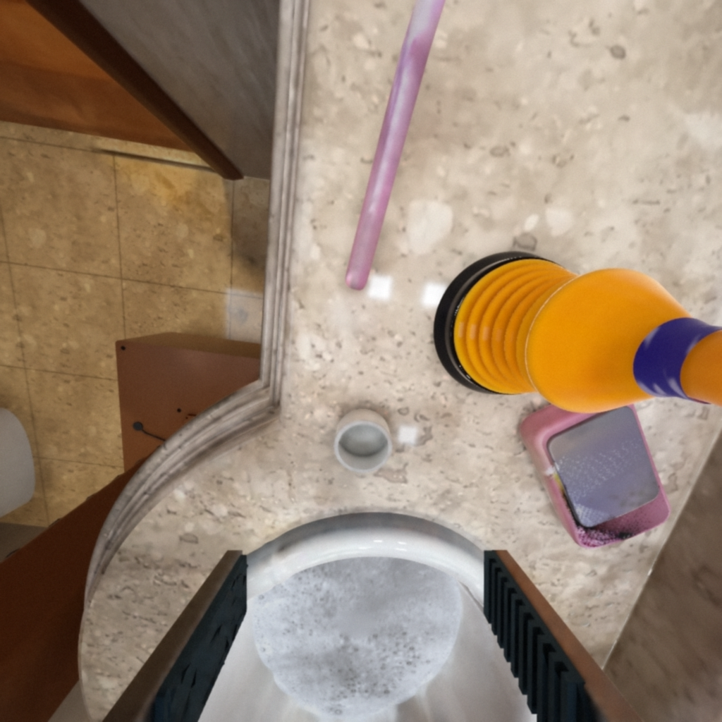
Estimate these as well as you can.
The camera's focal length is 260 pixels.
**Which one is closer up, the yellow-orange plunger near column 543, row 350 or the surface at column 317, row 718?
A) the surface at column 317, row 718
B) the yellow-orange plunger near column 543, row 350**
B)

**Can you tell if the pink brush handle near column 423, row 39 is more than 9 inches away from the camera?
A) No
B) Yes**
A)

**Camera distance of the surface at column 331, row 588?
A) 5.4 inches
B) 8.4 inches
C) 20.4 inches
D) 13.1 inches**
D)

**The surface at column 273, row 543 and the surface at column 546, row 308: which is further from the camera?
A) the surface at column 273, row 543
B) the surface at column 546, row 308**
A)

**I'd like to know the distance between the surface at column 273, row 543 and the yellow-orange plunger near column 543, row 350.
A) 17.6 inches
B) 2.9 inches
C) 9.6 inches
D) 5.2 inches**
C)

